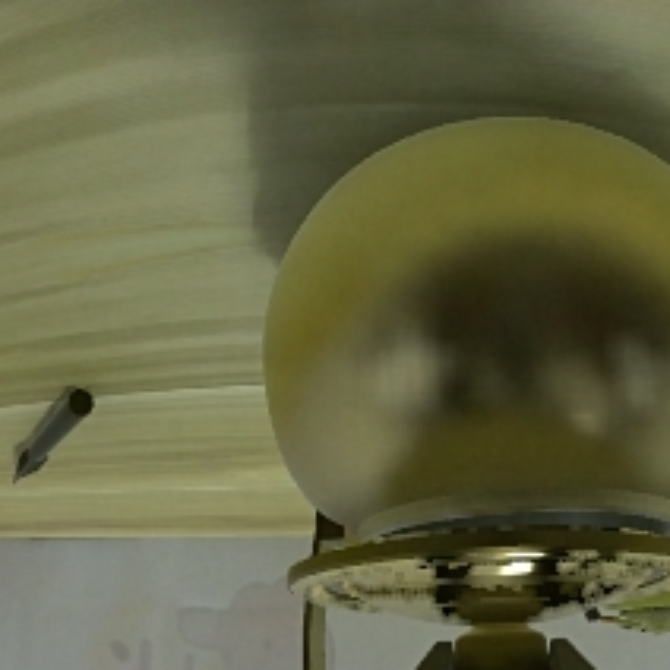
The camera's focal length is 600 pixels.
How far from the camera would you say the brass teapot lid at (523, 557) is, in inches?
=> 2.7 in
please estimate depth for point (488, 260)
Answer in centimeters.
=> 9.7 cm
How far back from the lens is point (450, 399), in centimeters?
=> 9.6 cm
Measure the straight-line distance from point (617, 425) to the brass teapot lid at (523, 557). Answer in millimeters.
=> 35 mm
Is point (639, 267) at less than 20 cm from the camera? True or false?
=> true
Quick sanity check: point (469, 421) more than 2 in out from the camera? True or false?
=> true
